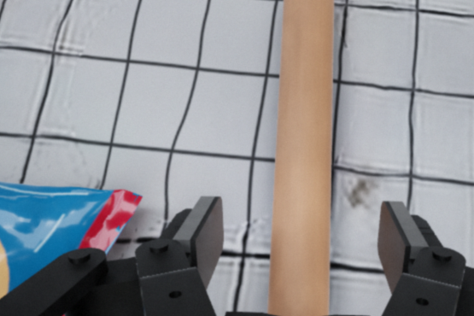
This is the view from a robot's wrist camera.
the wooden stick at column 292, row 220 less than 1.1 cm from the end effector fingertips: No.
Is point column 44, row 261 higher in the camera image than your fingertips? No.
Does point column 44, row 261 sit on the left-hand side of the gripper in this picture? Yes.
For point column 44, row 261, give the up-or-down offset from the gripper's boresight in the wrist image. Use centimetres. 2.1 cm down.
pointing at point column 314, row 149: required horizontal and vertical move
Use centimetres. 0.5 cm right, 1.8 cm up.
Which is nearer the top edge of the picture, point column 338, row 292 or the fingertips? The fingertips.
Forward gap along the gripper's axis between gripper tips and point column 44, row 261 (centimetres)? 0.7 cm.
